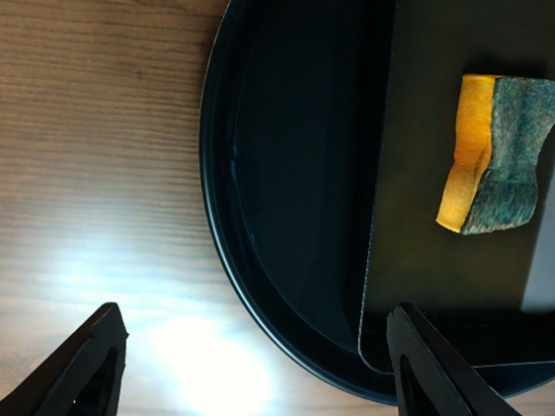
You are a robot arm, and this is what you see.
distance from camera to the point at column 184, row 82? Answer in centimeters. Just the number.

21.9

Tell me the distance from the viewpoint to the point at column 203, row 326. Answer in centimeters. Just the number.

25.8

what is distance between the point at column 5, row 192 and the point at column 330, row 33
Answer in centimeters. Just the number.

20.5

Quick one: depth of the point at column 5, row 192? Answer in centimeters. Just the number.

21.5

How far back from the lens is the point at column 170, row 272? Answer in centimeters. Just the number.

24.5

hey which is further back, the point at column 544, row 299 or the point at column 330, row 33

point at column 544, row 299

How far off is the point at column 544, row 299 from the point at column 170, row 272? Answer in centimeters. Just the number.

26.8

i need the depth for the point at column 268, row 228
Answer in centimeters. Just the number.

24.7

